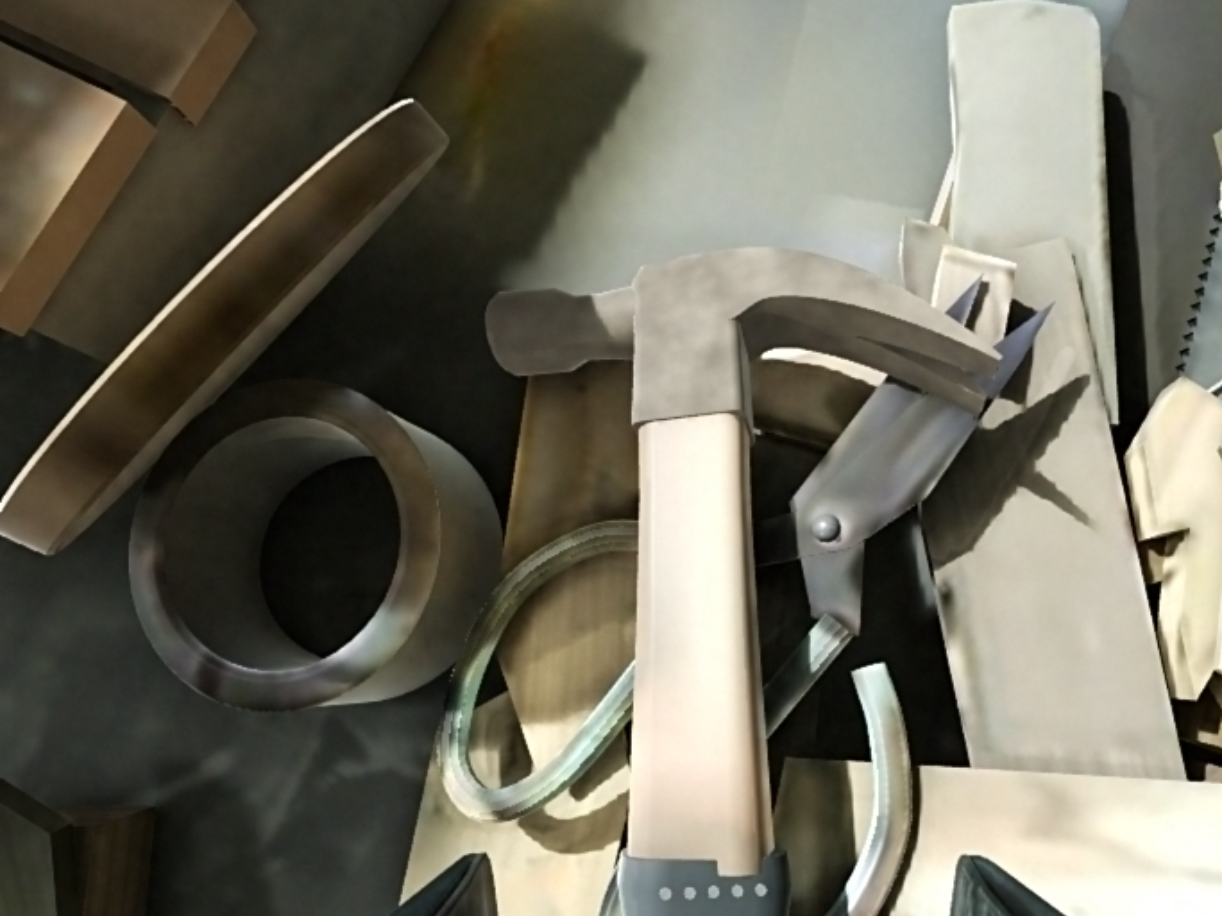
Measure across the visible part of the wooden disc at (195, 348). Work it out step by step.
True span ≈ 13.3 cm
Edges: (10, 539), (425, 111)
Apparent span = sqrt((425 - 10)^2 + (539 - 111)^2) = 596 px
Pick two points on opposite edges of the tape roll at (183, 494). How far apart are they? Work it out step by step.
True span ≈ 9.8 cm
Edges: (227, 704), (388, 411)
Apparent span = sqrt((388 - 227)^2 + (704 - 411)^2) = 334 px
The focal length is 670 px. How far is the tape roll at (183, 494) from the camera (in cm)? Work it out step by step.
Distance from the camera = focal length * true span / apparent span = 670 * 9.8 / 334 = 19.7 cm
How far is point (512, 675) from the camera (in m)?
0.21
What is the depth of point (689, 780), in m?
0.15
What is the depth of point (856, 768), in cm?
18.0
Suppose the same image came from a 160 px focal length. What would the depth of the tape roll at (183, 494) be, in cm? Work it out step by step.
Distance from the camera = focal length * true span / apparent span = 160 * 9.8 / 334 = 4.7 cm
